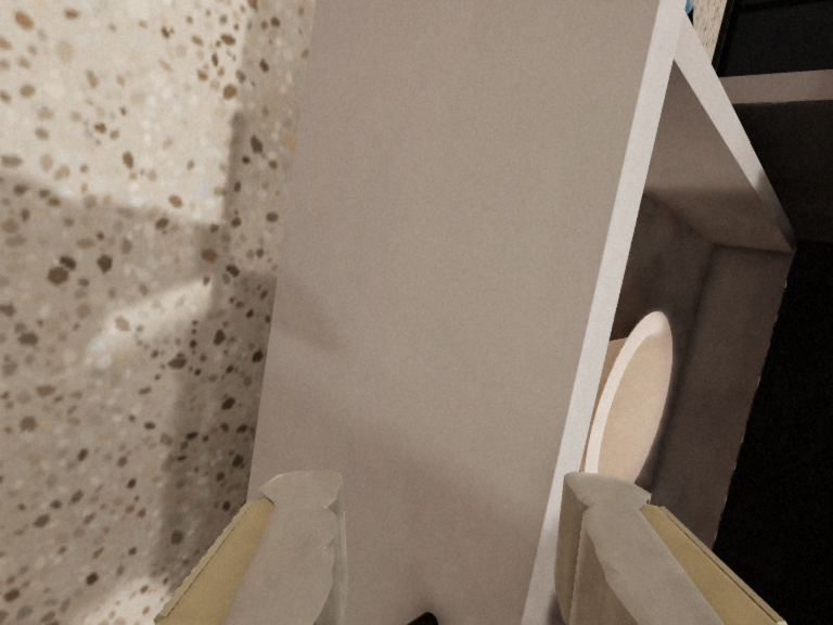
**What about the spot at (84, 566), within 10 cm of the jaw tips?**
Nope

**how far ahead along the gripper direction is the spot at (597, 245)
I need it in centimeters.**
3.9 cm

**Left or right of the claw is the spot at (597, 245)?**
Right

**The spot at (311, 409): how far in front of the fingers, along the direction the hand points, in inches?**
3.5 in

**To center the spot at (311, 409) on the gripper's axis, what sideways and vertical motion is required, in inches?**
2.0 in left, 0.9 in down

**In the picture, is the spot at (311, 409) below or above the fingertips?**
Above

